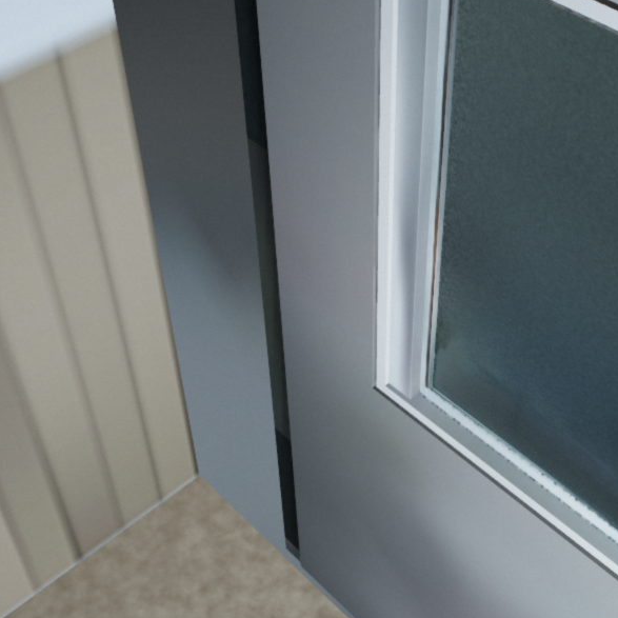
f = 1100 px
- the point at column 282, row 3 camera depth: 6 ft
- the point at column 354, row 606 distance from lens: 9 ft
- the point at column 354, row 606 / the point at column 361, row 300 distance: 4 ft
